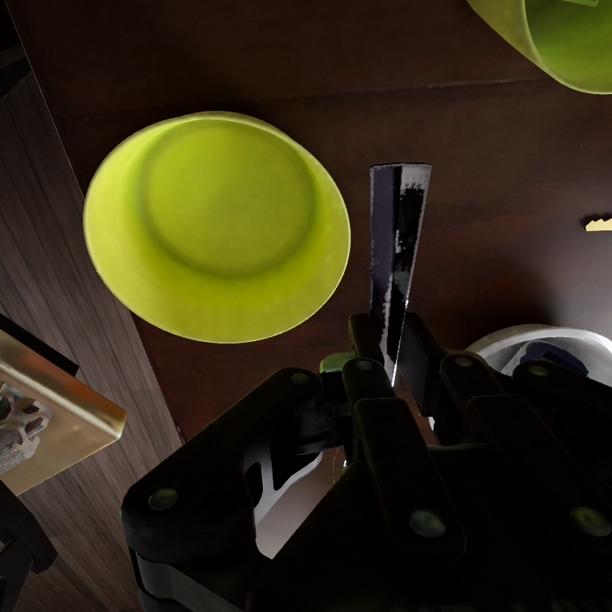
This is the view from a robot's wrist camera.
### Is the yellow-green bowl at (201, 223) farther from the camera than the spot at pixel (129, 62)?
yes

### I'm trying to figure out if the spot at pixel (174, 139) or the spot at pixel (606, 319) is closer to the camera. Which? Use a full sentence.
Depth-wise, of the spot at pixel (174, 139) and the spot at pixel (606, 319), the nearer is the spot at pixel (174, 139).

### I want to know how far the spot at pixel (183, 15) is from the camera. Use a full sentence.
The camera depth at the spot at pixel (183, 15) is 191 millimeters.

